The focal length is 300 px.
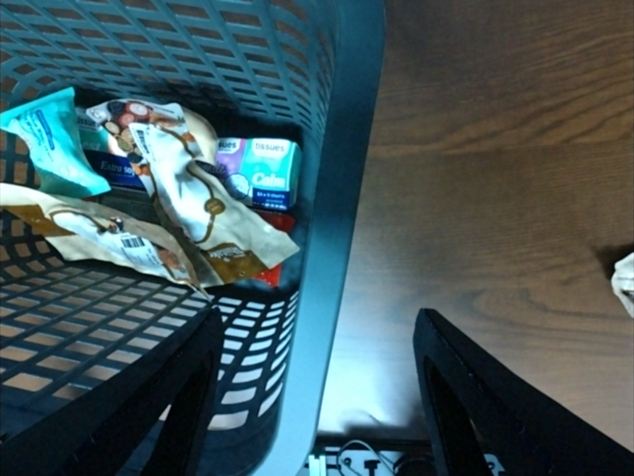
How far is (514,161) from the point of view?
1.259 feet

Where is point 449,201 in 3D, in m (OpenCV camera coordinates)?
(0.173, -0.048, 0.396)

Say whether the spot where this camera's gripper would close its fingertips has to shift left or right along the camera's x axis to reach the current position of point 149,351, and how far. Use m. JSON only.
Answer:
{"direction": "left", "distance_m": 0.037}

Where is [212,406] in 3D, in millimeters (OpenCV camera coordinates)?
(-29, 47, 84)

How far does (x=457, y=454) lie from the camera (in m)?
0.069

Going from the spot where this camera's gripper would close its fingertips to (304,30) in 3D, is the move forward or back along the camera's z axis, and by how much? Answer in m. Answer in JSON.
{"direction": "forward", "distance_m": 0.088}

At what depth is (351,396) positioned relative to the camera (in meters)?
0.435

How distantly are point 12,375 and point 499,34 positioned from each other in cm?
58.0

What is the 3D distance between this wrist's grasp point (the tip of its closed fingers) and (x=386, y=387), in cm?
39.5

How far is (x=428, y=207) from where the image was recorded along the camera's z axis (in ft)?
1.311

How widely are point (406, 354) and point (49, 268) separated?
481 mm

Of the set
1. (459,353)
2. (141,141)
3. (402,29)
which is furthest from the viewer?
(402,29)

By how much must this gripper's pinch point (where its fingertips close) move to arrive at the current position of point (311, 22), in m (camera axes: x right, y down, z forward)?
(-0.003, -0.145, 0.074)

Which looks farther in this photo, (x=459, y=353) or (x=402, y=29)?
(x=402, y=29)

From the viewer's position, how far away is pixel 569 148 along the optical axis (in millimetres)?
376

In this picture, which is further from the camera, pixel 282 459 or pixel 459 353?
pixel 282 459

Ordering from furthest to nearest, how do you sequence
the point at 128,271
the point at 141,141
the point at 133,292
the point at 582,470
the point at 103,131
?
the point at 133,292 > the point at 128,271 > the point at 103,131 > the point at 141,141 > the point at 582,470

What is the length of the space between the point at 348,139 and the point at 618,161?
43.3cm

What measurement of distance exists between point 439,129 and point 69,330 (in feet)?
2.023

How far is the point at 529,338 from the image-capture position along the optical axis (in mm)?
402

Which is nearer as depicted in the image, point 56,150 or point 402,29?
point 56,150

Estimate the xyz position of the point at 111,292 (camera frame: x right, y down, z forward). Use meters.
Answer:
(-0.239, 0.064, 0.352)

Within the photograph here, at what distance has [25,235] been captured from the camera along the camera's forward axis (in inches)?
15.07

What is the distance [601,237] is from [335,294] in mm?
427

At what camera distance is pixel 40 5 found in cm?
22.1

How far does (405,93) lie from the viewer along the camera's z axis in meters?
0.389

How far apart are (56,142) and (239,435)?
0.327 meters
